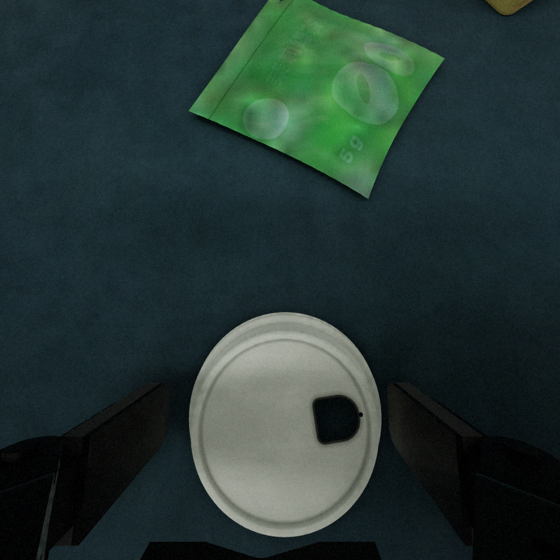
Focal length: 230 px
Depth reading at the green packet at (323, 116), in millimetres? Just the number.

101

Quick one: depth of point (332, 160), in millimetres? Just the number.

103

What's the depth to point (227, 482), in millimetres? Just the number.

88

